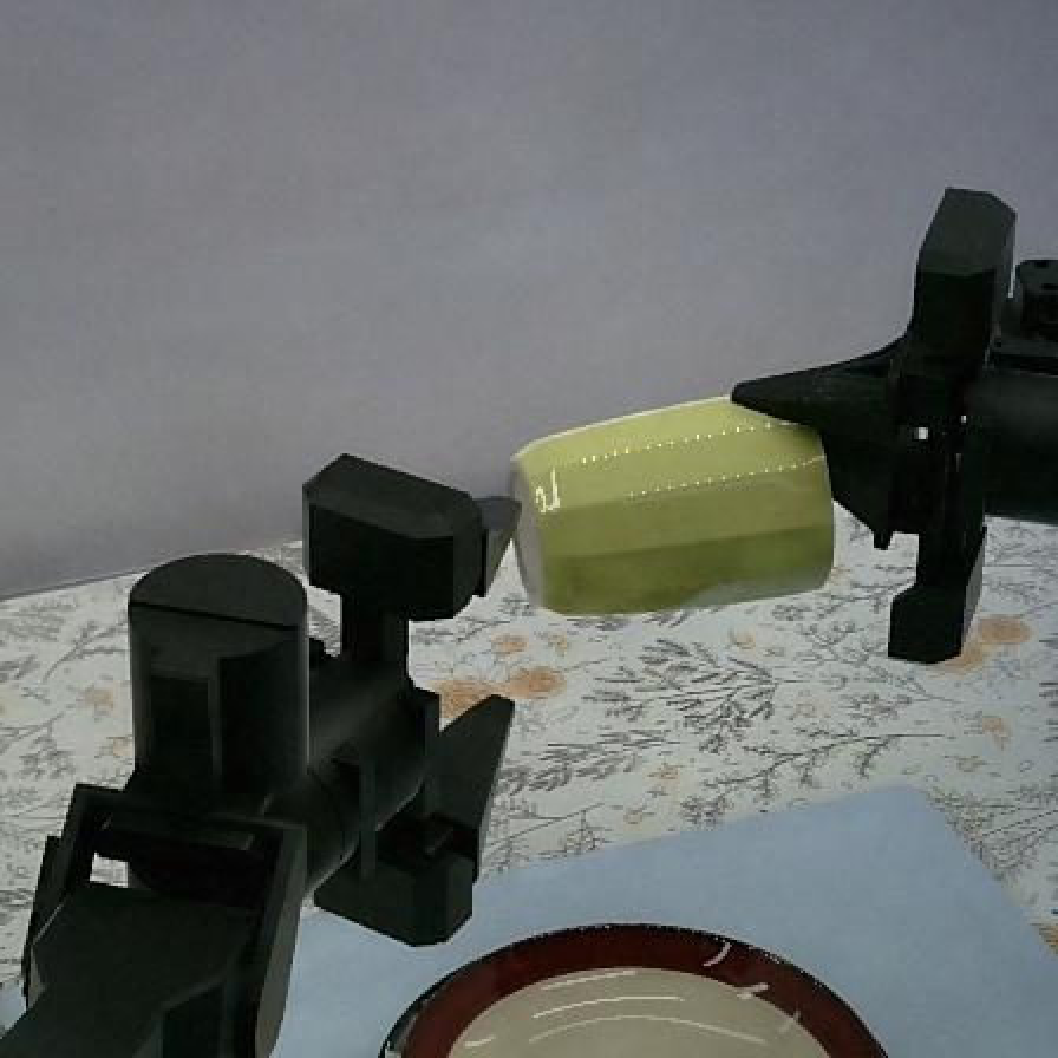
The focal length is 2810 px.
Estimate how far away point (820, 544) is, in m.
1.097
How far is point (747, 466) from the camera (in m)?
1.090
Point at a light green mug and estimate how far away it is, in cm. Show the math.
Position in the image: (627, 518)
Edges: (658, 409), (683, 608)
Apparent size = sqrt((683 - 658)**2 + (608 - 409)**2) = 201 px
Physical size ~ 8.0 cm
Distance = focal length * physical size / apparent size = 2810 * 8.0 / 201 = 111.8 cm
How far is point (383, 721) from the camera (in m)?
0.964
